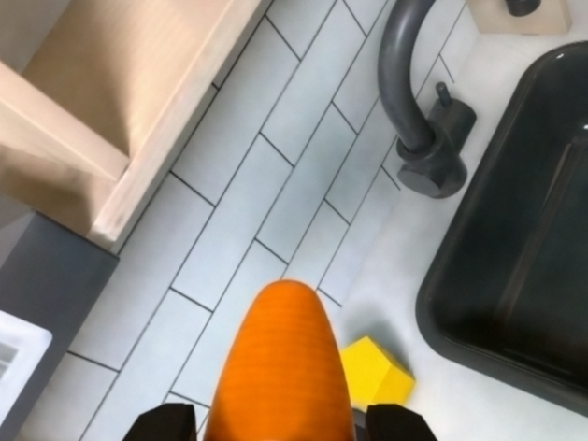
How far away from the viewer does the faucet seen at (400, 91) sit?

~35.9 centimetres

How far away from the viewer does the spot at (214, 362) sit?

~35.2 centimetres

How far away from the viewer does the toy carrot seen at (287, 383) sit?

~13.3 centimetres

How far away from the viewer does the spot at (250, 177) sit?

~34.1 centimetres

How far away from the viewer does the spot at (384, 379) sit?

~34.7 centimetres

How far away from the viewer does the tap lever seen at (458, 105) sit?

~41.2 centimetres

